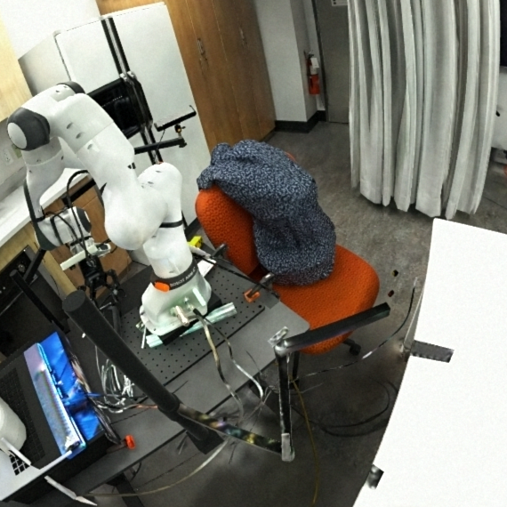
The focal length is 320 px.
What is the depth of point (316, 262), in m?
1.19
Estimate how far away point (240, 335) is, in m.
0.85
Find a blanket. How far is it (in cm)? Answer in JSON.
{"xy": [268, 193], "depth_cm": 104.4}
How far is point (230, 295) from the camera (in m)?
0.95
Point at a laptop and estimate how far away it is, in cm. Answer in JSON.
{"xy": [35, 384], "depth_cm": 69.1}
